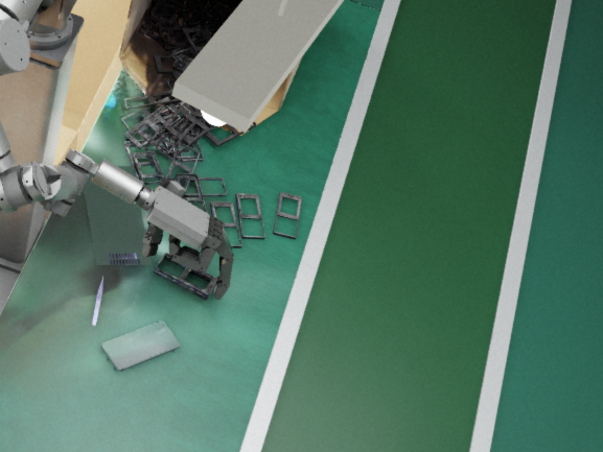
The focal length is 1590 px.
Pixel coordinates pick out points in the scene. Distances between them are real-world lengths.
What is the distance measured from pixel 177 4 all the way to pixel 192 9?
41 mm

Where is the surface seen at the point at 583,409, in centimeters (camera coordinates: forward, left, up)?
(334.7, -59.3, -38.6)

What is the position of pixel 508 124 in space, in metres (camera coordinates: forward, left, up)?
(3.898, -0.506, 0.248)

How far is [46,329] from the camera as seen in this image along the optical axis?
10.297 ft

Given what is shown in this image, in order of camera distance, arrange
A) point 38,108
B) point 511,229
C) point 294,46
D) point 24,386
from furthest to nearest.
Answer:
point 511,229
point 38,108
point 24,386
point 294,46

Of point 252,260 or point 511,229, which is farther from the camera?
point 511,229

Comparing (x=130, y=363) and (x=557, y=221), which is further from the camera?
(x=557, y=221)

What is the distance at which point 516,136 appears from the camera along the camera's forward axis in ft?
12.722

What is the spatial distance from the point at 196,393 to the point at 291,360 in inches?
8.83

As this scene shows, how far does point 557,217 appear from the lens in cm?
371.7

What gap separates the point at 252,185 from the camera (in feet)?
11.617

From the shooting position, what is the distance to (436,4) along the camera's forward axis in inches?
163.11

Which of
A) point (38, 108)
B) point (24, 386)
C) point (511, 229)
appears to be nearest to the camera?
point (24, 386)

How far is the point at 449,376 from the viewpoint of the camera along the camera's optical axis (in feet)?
10.894

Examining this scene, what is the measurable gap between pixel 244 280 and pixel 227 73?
2.026m

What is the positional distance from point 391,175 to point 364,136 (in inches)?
5.15

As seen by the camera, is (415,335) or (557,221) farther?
(557,221)

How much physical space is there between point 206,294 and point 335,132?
0.639m

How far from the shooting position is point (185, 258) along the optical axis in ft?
10.193

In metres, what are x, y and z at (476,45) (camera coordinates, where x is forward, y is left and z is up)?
(4.072, -0.446, 0.462)

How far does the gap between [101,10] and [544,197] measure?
135.2 cm

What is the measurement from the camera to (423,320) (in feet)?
11.170

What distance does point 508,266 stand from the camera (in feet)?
11.679
